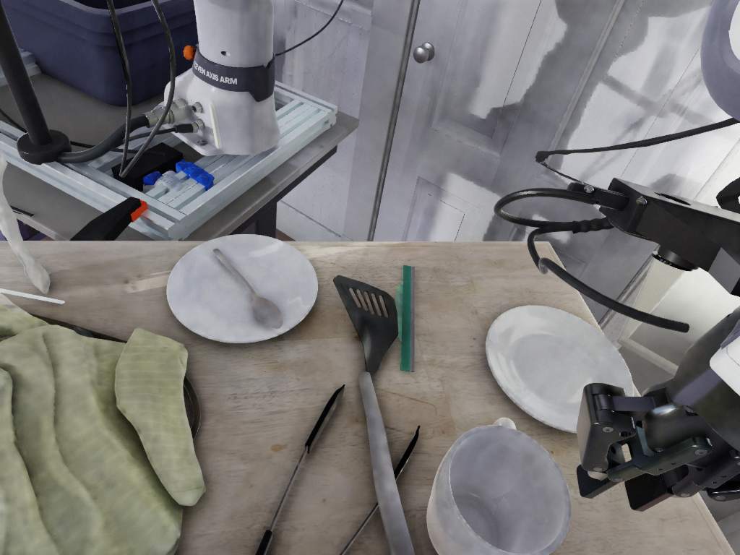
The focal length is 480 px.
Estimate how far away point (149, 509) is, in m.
0.368
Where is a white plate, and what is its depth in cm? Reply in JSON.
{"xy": [543, 359], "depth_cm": 56.5}
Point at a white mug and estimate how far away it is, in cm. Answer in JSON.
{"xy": [493, 480], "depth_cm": 41.9}
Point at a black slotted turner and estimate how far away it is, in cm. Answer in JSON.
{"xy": [376, 333], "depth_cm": 53.4}
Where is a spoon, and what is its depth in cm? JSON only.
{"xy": [263, 306], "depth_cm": 54.8}
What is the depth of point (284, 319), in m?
0.542
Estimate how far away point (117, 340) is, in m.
0.497
